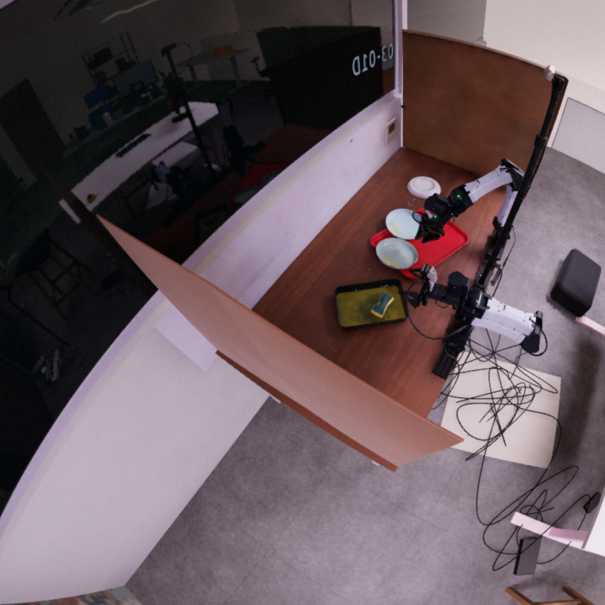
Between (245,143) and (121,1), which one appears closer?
(121,1)

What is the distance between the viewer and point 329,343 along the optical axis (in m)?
1.194

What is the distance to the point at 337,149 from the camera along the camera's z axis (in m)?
1.292

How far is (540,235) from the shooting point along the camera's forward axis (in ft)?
7.074

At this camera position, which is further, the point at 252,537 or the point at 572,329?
the point at 572,329

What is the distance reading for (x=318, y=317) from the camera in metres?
1.261

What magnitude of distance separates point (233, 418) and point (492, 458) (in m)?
1.457

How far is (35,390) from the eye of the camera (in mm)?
672

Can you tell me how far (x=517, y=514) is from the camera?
1197 millimetres

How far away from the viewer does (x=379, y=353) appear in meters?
1.136

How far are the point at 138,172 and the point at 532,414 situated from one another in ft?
7.142

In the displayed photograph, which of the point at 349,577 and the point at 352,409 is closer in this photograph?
the point at 352,409

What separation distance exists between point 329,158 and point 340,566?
2.001m

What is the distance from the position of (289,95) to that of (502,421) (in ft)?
6.353

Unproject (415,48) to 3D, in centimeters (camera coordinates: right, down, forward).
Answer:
(53.5, -129.0, 120.0)

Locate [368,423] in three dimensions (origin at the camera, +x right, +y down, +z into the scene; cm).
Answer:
(10.9, 20.6, 51.3)

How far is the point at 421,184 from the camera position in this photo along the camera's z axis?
155.4 cm
